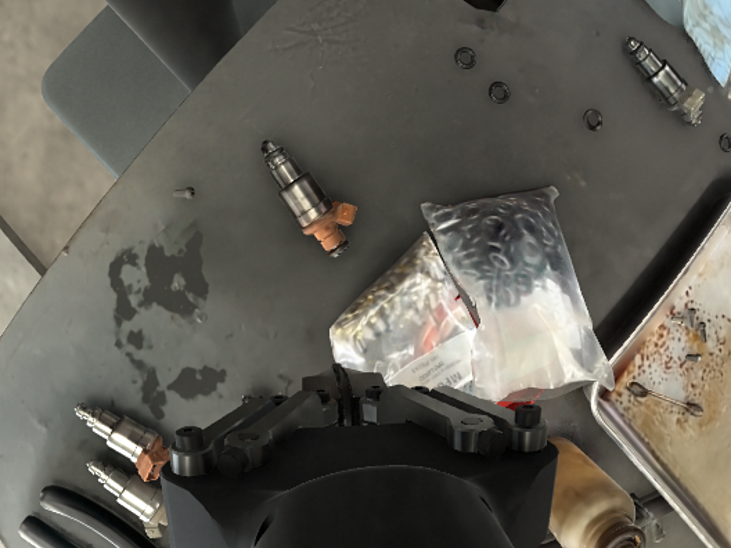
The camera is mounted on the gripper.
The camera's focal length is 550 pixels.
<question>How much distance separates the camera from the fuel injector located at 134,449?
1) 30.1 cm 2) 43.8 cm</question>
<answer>1</answer>
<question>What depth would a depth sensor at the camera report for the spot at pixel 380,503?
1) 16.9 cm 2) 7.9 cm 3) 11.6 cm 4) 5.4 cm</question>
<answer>2</answer>
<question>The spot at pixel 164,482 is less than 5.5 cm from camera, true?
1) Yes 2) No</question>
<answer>2</answer>
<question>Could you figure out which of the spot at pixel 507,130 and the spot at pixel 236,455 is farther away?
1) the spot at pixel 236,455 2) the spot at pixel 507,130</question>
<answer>2</answer>
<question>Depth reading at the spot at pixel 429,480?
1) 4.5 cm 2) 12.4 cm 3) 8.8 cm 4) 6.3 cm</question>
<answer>3</answer>
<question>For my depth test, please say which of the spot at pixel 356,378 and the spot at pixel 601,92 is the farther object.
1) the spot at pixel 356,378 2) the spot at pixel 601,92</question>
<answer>2</answer>
